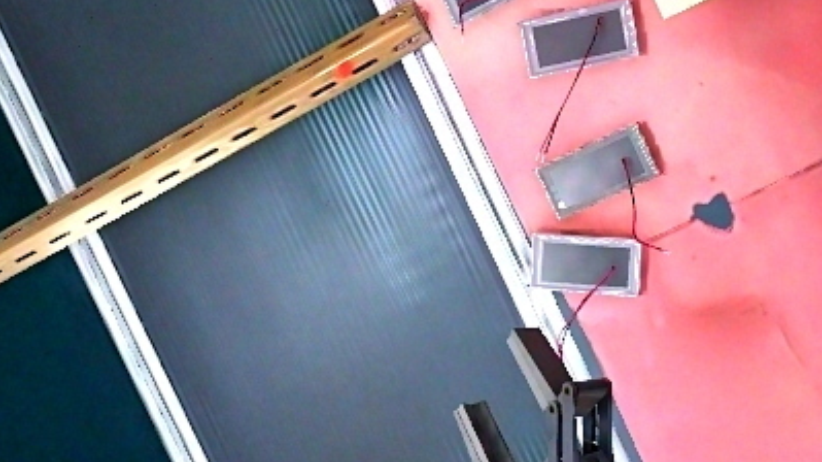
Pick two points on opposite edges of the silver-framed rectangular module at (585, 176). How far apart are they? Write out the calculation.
True size ≈ 11.1 cm
Opposite edges: (546, 195), (648, 148)
Size in the image = √((648 - 546)² + (195 - 148)²) = 112 px
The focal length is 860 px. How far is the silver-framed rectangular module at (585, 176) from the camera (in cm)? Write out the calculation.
Distance = focal length · true size / size in the image = 860 · 11.1 / 112 = 85.2 cm
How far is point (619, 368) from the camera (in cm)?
88.9
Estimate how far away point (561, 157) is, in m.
0.861
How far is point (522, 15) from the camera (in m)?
0.869
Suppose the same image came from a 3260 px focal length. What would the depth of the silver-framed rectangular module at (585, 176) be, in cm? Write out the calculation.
Distance = focal length · true size / size in the image = 3260 · 11.1 / 112 = 323.1 cm
